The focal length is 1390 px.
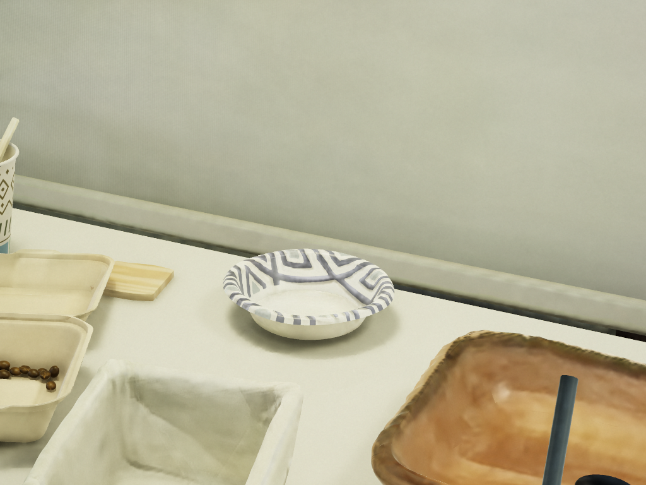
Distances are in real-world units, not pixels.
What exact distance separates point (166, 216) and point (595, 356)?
1.865 ft

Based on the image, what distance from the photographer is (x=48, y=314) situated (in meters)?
1.157

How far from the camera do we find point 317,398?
3.684ft

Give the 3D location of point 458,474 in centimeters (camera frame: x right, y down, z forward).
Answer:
(9.7, 16.7, 100.1)

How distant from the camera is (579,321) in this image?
1347mm

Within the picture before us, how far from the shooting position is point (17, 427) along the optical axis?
1.026 metres

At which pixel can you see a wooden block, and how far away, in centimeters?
(138, 280), 129.8 centimeters

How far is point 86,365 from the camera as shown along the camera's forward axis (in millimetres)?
1159

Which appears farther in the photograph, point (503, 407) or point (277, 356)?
point (277, 356)

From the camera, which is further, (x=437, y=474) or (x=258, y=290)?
(x=258, y=290)

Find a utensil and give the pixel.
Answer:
[2,148]

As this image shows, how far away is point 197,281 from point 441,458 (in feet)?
1.295

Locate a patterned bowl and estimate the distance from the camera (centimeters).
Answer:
(281, 290), 129.2 centimeters

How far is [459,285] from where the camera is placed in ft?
4.538

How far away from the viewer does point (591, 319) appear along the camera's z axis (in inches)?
52.80

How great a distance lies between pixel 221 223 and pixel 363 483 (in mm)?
514

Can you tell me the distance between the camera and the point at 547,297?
1.351 m

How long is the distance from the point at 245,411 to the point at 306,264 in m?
0.351

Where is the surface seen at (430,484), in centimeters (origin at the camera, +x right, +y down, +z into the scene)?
(7.0, 15.6, 90.1)

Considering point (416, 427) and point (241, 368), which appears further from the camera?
point (241, 368)
